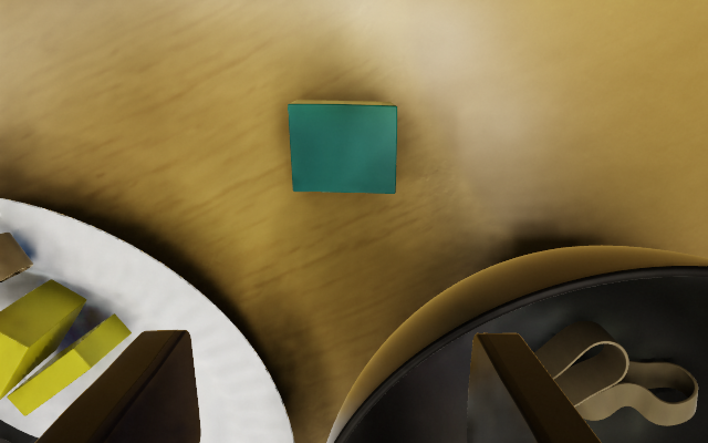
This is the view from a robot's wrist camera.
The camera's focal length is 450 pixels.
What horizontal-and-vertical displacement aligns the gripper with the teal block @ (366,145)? right: 0.7 cm, then up: 3.4 cm
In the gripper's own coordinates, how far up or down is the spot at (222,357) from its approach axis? down: 4.3 cm
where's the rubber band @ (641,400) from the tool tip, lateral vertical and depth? right: 10.7 cm, then down: 5.8 cm, then forward: 7.4 cm
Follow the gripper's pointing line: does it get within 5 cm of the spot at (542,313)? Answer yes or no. no
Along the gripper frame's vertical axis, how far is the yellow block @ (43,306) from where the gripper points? down: 2.1 cm
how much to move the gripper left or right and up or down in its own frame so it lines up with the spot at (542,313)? right: 7.3 cm, then down: 2.9 cm
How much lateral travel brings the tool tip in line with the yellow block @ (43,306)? left: 10.2 cm
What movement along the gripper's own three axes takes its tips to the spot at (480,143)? right: 4.8 cm, then up: 3.2 cm, then forward: 9.1 cm
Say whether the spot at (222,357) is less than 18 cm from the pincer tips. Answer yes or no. yes
